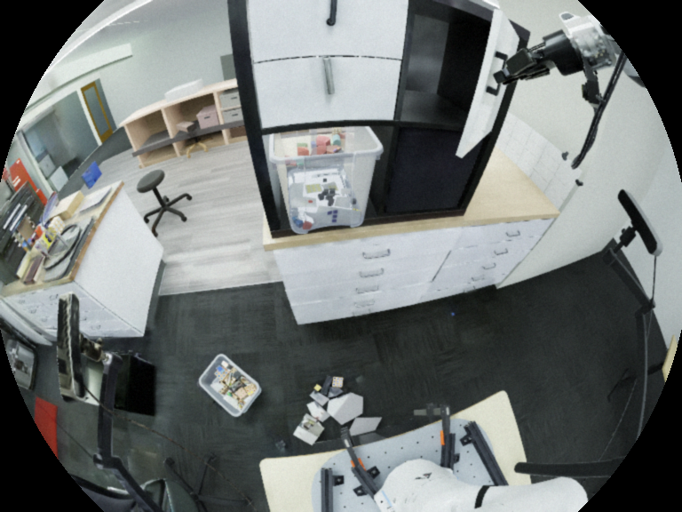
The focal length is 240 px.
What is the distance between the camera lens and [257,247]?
1896 millimetres

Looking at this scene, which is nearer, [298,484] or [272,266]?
[298,484]

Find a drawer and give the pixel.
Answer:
(427, 276)

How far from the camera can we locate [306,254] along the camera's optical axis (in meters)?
0.87

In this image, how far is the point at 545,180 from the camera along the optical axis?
106.3 cm

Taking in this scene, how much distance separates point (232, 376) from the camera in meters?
1.22

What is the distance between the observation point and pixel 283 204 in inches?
33.74

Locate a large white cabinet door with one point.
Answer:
(503,40)

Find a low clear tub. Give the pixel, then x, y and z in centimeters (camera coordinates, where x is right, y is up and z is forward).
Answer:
(207, 378), at (-81.4, -74.4, 117.6)

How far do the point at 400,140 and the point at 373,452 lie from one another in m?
0.80

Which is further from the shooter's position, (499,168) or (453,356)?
(453,356)

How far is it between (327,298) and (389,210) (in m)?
0.58

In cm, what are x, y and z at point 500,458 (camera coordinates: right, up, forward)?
(42.5, -53.8, 37.4)

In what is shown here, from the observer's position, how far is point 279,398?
1220 mm

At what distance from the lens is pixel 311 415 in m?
1.17

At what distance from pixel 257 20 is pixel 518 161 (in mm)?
1706

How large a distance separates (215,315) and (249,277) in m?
0.39

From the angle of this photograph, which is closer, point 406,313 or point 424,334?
point 424,334

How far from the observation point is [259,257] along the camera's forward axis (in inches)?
72.32

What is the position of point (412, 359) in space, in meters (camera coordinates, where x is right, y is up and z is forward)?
(0.455, -0.658, 1.387)
